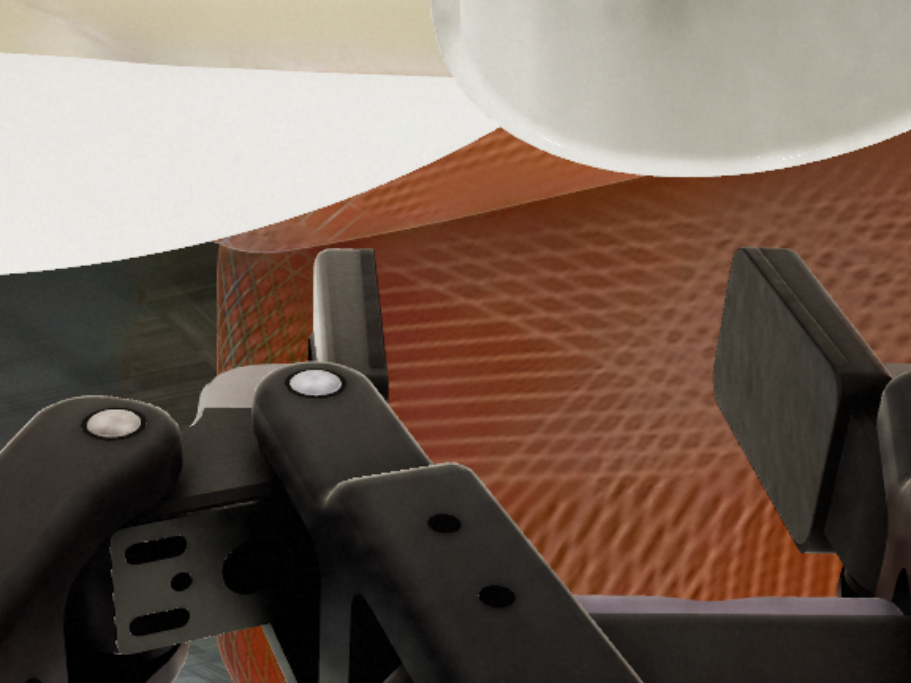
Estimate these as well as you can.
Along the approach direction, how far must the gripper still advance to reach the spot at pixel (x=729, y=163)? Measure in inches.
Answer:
2.0 inches or so.
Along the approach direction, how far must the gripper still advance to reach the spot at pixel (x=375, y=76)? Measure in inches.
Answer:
8.8 inches or so.
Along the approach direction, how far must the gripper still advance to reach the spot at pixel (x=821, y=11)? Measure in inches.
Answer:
2.6 inches or so.
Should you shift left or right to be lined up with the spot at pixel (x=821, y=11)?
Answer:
Hmm, right.
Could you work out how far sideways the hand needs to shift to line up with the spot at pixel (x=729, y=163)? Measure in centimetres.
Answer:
It comes to 3.8 centimetres to the right.
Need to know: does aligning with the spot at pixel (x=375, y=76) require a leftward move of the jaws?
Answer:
Yep
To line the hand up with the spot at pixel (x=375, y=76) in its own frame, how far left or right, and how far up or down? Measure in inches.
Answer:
It's 0.5 inches to the left and 1.2 inches down in the gripper's frame.
